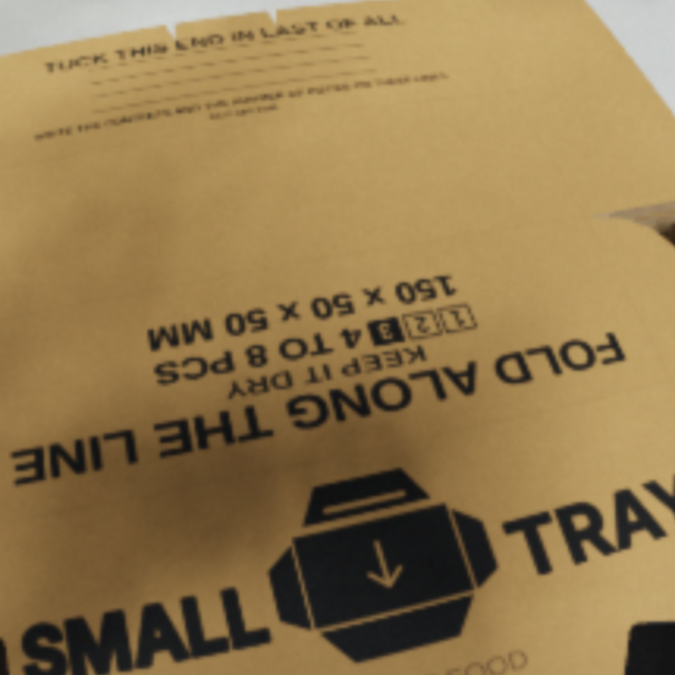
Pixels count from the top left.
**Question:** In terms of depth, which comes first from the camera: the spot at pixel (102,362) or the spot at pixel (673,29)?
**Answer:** the spot at pixel (102,362)

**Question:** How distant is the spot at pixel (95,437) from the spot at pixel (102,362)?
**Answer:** 1.8 centimetres

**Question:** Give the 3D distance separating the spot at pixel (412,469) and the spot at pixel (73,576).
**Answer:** 7.0 centimetres

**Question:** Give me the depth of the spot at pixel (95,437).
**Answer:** 16.5 centimetres

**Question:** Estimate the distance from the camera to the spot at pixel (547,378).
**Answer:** 17.9 centimetres

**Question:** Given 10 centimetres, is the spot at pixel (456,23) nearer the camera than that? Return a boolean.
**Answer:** false

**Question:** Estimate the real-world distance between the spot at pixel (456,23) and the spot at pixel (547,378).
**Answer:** 13.3 centimetres

